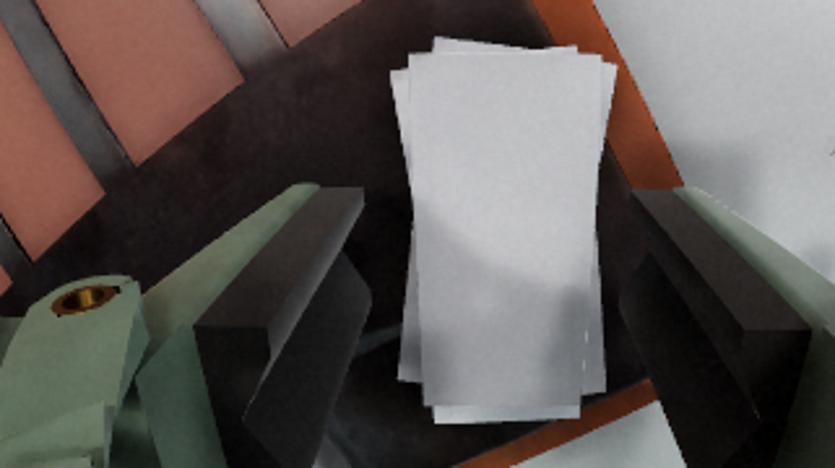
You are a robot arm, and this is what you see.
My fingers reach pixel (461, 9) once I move one centimetre left, four centimetres up and three centimetres forward.
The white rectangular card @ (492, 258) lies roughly two centimetres from the fingertips.
